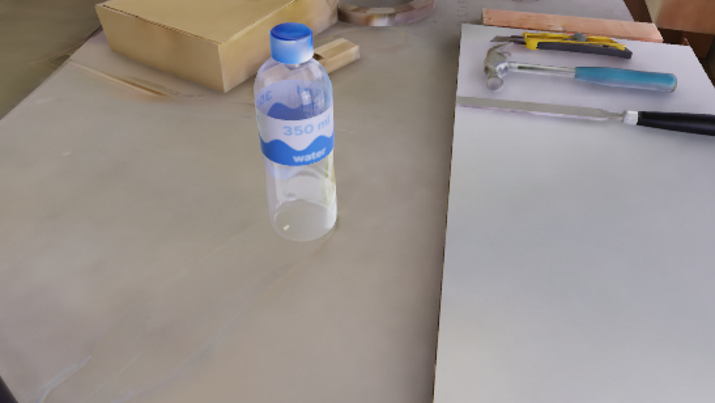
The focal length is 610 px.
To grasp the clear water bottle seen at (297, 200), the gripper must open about 6 cm.
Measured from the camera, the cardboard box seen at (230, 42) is 75 cm away.
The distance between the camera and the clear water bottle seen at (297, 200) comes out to 54 cm.
